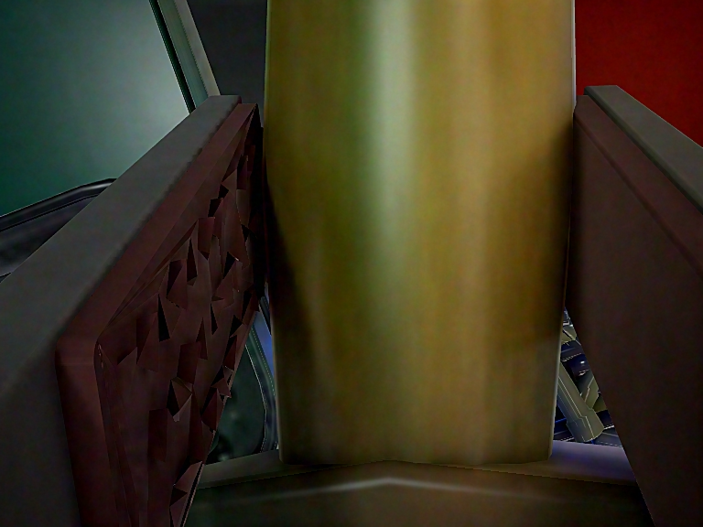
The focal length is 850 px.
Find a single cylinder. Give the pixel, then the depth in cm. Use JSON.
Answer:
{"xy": [568, 404], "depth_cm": 42.5}

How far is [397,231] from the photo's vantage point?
75 millimetres

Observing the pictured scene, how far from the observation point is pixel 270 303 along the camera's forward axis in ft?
0.28

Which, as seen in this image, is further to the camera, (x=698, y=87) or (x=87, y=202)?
(x=698, y=87)

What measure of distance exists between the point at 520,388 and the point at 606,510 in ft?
0.04

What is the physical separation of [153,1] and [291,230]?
0.17m

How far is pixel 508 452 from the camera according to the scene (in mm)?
76

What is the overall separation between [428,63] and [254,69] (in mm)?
928

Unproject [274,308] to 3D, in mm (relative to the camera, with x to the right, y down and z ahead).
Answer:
(-7, 4, 82)

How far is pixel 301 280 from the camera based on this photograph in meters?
0.08

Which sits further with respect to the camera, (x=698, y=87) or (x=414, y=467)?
(x=698, y=87)

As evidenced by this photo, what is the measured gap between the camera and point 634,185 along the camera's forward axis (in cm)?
6.1

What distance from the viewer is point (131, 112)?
0.23 metres

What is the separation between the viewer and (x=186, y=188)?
0.209ft

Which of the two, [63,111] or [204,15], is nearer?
[63,111]

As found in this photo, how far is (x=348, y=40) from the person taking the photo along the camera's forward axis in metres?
0.08

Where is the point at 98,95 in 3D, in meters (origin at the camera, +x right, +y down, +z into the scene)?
(-0.068, -0.045, 0.227)

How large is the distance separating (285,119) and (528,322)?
1.16 inches
